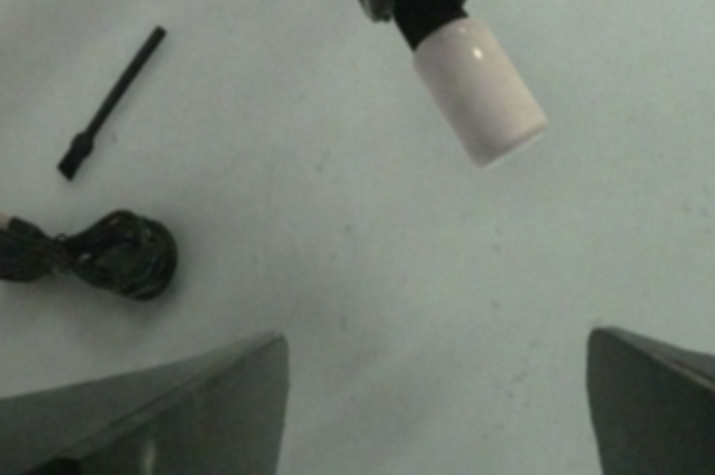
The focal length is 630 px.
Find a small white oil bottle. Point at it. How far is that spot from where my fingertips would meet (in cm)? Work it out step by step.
Where the fingertips would meet: at (441, 410), depth ≈ 10.9 cm
Small white oil bottle: at (460, 63), depth ≈ 13.5 cm
Forward = object depth - fingertip depth = 13.5 - 10.9 = 2.6 cm
Right of the fingertips ≈ 0.5 cm
Down from the fingertips ≈ -6.7 cm
Distance = sqrt(forward^2 + right^2 + down^2) = sqrt(2.6^2 + 0.5^2 + (-6.7)^2) = 7.2 cm
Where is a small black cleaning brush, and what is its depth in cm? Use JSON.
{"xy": [76, 154], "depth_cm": 24.9}
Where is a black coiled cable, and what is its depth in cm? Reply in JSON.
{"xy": [39, 257], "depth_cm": 21.9}
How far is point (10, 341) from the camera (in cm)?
23.0
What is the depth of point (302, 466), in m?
0.19
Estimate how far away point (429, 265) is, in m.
0.20
